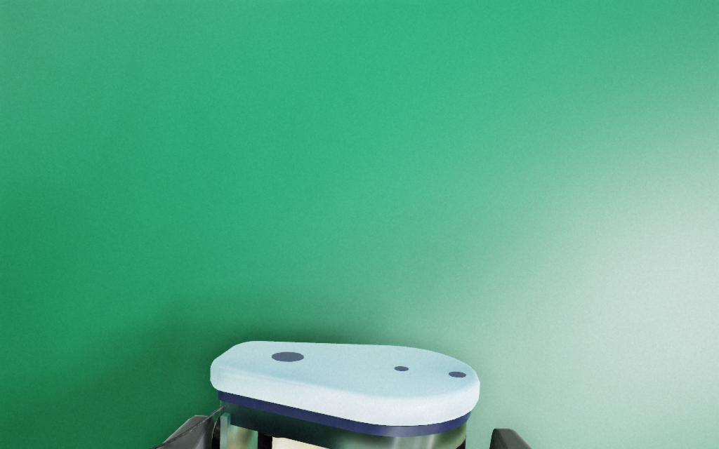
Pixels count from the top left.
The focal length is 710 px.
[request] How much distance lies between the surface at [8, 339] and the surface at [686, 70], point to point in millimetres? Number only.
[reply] 125
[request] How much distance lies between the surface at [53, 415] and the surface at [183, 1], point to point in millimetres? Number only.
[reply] 74
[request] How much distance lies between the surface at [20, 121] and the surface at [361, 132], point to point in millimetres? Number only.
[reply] 58
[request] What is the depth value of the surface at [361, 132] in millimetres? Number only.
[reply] 120
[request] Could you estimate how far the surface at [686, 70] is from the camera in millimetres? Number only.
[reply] 120
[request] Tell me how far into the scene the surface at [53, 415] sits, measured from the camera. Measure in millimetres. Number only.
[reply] 122
